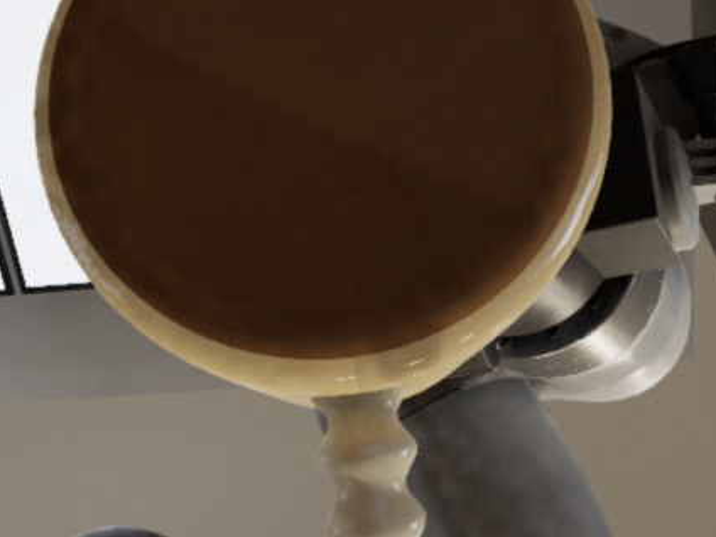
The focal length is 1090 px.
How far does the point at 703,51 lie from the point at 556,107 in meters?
0.213

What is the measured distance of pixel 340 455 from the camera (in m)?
0.171

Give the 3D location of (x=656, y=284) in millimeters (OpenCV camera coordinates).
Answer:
(112, 6, 411)

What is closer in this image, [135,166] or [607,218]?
[135,166]

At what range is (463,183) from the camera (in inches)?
6.51

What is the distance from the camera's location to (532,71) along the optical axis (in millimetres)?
169

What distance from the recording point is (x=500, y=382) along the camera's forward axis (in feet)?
1.533

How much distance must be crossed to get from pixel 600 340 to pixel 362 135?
24.7 cm

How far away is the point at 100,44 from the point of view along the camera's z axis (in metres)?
0.172

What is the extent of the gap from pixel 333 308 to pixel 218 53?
0.044m

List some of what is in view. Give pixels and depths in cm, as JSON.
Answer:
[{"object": "beige cup", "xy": [353, 208], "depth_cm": 16.5}]

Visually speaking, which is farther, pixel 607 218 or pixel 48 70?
pixel 607 218

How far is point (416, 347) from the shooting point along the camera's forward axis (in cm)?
16.1

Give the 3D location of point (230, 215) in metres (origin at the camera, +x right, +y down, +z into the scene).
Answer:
(-0.019, -0.008, 0.165)

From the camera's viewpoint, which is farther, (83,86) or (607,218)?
(607,218)

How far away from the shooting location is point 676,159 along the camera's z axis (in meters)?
0.334

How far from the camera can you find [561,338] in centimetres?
38.5

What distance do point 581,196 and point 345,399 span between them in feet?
0.159
